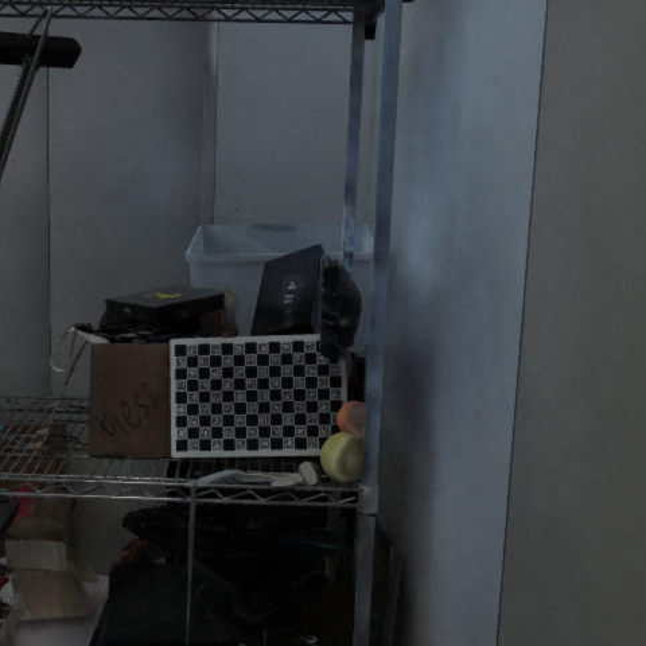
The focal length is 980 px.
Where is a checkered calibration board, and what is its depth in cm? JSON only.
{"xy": [211, 415], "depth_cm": 168.0}
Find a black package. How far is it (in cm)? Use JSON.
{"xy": [156, 303], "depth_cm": 178.6}
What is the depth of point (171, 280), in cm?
271.2
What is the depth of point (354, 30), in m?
1.962
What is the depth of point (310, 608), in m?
2.147
